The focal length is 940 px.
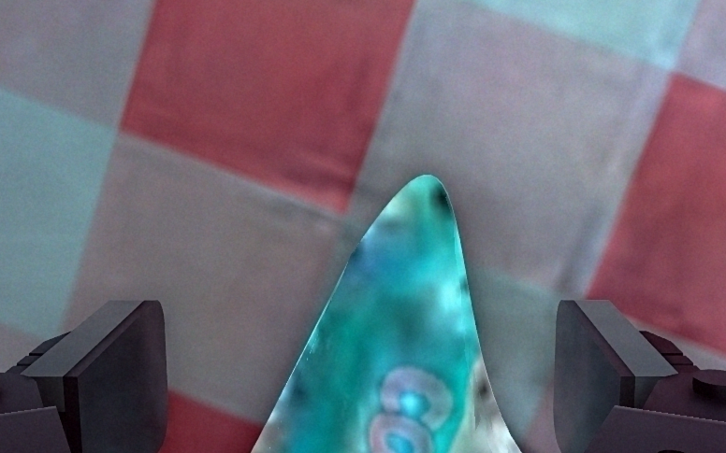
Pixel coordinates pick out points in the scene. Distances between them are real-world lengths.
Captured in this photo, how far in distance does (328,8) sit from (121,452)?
0.074 meters

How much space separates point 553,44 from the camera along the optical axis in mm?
145

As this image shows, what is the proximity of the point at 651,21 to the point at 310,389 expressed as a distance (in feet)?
0.254

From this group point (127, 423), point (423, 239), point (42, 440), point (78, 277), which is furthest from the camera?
point (78, 277)

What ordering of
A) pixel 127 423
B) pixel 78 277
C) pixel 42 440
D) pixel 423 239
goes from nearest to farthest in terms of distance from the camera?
1. pixel 42 440
2. pixel 127 423
3. pixel 423 239
4. pixel 78 277

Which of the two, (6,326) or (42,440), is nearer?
(42,440)

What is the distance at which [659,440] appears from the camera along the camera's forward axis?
0.069 meters

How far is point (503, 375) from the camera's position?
155 millimetres

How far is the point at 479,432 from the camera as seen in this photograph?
142 mm

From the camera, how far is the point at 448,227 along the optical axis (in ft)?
0.463

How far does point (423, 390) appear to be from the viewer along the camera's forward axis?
0.141m

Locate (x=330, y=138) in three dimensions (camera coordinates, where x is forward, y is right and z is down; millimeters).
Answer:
(152, -5, -14)

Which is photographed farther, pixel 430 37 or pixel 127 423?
pixel 430 37

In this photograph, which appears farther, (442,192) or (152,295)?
(152,295)

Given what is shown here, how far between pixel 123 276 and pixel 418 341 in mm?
54

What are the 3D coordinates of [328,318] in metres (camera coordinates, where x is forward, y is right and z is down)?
(0.146, -0.005, 0.014)

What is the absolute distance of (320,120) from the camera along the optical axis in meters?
0.152

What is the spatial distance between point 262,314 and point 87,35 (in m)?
0.054

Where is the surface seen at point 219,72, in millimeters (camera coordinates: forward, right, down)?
(153, -23, -25)

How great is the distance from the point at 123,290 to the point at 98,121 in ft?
0.095

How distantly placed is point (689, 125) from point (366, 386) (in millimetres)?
64

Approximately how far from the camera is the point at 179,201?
158mm

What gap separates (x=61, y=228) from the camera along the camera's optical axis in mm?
162
